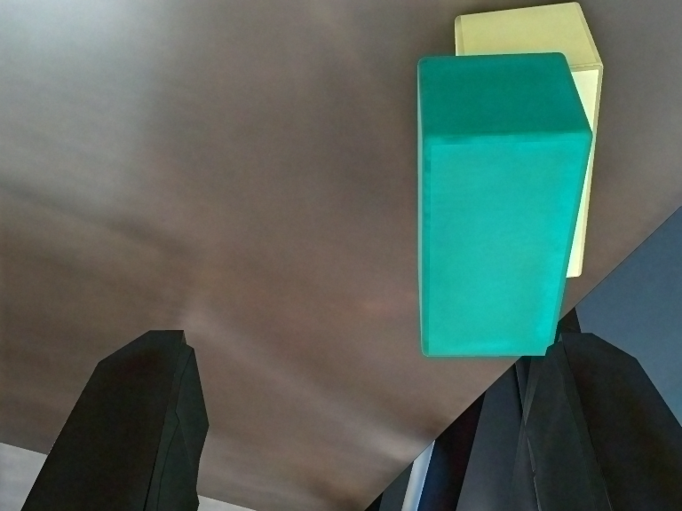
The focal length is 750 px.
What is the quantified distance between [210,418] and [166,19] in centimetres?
16.5

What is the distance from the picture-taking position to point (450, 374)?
0.267 m

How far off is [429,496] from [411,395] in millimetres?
49

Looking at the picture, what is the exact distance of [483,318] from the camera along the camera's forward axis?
161mm

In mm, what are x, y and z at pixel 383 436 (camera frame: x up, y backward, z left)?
(-71, -296, -17)

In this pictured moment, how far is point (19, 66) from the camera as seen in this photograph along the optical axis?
0.617ft

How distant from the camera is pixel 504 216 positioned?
14.1cm

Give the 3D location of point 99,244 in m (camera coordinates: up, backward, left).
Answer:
(0.003, -0.230, 0.074)

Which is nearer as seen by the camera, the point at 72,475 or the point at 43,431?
the point at 72,475

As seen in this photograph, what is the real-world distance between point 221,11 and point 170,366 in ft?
0.335

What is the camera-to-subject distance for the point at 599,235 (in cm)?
21.9

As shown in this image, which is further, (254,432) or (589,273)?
(254,432)

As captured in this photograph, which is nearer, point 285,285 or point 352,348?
point 285,285

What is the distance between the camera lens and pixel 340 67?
0.607 ft

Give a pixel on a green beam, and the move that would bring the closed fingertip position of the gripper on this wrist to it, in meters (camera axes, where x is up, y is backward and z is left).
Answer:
[517, 125], offset (0.041, -0.013, -0.026)

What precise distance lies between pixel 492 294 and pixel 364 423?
5.83 inches

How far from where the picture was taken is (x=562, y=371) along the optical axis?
10.4 cm

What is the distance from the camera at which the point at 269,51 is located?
0.183 metres
